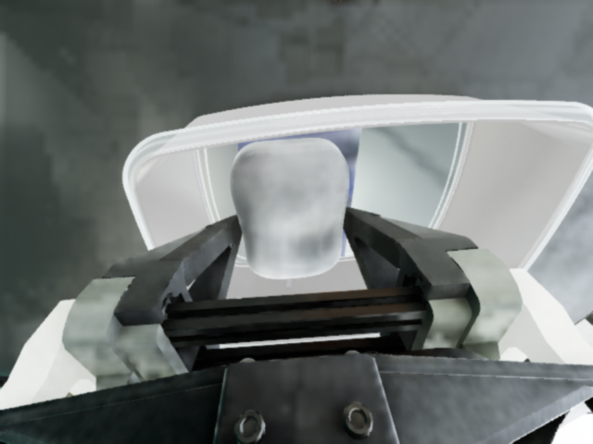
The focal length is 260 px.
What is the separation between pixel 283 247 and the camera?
0.134m

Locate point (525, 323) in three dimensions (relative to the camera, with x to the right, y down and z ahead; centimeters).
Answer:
(6.6, 2.9, 7.3)

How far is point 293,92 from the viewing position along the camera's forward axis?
6.02 inches

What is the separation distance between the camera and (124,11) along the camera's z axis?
0.126 m

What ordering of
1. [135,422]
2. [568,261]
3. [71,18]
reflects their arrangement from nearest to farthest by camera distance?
[135,422], [71,18], [568,261]

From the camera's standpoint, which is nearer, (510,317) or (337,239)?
(510,317)

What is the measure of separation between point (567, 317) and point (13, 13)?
25.2 cm

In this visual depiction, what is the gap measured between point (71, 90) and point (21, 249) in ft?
0.479

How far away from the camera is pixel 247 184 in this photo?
11.9 centimetres

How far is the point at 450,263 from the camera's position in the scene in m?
0.078

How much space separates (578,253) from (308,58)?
330 millimetres

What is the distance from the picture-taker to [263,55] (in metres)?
0.141

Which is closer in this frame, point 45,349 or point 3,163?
point 45,349

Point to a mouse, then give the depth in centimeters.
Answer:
(280,240), 13.1 centimeters

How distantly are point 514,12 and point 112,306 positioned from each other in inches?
8.99

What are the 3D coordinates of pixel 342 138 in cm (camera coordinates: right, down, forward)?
(2.7, -4.9, 14.9)

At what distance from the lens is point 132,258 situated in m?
0.090

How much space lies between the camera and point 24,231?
0.194 meters
